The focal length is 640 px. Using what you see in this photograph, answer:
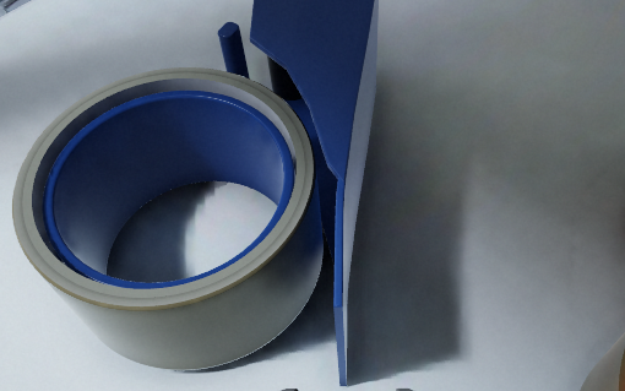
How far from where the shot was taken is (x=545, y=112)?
0.263 m

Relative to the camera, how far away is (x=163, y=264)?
233mm

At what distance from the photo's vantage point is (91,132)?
20.8 centimetres

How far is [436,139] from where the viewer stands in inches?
10.16

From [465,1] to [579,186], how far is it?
114 millimetres

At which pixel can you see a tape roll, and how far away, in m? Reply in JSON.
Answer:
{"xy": [210, 336], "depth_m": 0.186}

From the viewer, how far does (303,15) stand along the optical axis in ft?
0.696

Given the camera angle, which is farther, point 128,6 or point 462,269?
point 128,6

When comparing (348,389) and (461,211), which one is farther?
(461,211)

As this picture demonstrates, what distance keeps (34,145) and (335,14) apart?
10.2cm

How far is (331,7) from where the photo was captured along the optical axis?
0.213 meters

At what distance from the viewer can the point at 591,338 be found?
20.6 centimetres

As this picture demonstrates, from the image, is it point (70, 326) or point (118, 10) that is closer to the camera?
point (70, 326)

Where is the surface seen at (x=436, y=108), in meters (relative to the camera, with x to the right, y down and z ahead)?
(0.053, -0.037, 0.268)

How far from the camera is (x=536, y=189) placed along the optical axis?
24.1 cm

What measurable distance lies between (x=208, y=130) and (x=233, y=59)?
36mm

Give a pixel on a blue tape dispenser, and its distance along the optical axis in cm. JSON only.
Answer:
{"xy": [316, 42], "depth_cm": 20.4}

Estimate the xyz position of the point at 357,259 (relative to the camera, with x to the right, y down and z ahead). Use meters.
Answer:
(0.016, 0.023, 0.229)

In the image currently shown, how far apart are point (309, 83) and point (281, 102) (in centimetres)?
1.4
